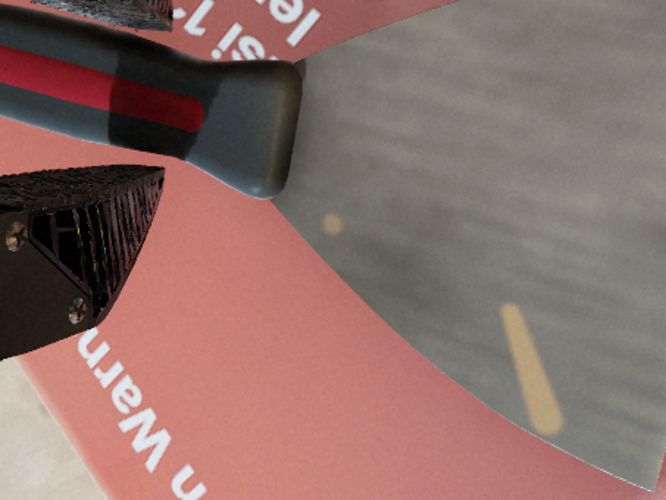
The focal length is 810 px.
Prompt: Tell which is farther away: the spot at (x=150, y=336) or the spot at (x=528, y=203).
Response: The spot at (x=150, y=336)

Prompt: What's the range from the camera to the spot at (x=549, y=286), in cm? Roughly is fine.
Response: 16 cm

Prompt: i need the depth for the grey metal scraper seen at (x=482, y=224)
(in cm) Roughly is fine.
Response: 16 cm

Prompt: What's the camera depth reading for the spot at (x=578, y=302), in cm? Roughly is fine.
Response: 16 cm

